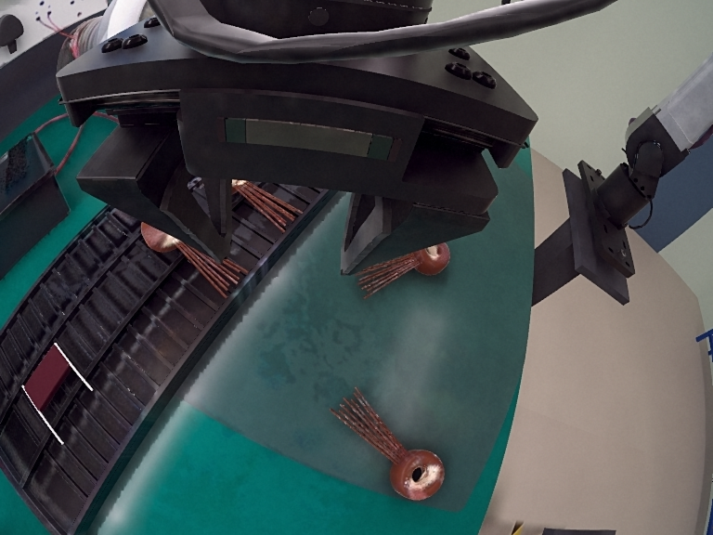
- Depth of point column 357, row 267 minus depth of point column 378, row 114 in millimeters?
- Estimated 72 mm.
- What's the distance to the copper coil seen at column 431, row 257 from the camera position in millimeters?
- I'd estimate 232 mm.
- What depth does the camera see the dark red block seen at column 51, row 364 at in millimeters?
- The depth is 117 mm.
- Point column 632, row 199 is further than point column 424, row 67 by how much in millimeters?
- Point column 632, row 199 is 211 mm farther back.
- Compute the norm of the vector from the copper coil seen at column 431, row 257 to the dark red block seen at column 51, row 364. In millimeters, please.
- Roughly 277 mm in a straight line.
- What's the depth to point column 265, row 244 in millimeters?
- Looks like 209 mm.
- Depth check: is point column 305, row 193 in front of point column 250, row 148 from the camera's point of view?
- no
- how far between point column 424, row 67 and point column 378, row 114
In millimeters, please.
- Straight line: 16 mm.
